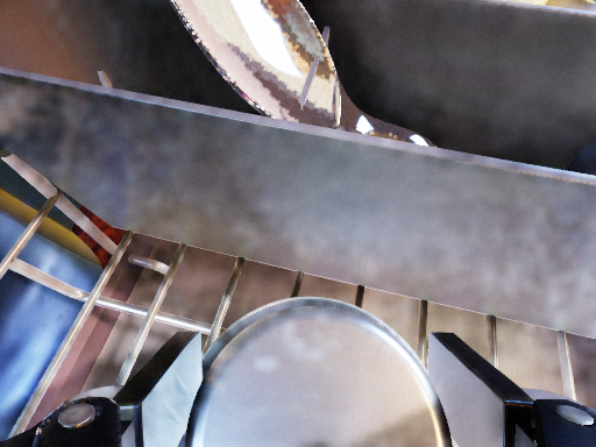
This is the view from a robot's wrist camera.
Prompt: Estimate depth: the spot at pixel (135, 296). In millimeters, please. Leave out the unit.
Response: 199

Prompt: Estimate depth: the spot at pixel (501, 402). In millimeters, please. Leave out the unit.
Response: 65

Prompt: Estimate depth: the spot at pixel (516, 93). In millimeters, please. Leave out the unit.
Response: 109

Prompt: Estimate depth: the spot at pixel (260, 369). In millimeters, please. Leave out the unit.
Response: 78

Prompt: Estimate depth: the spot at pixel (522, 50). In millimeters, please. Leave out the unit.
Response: 99

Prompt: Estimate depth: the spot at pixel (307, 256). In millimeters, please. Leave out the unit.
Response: 139

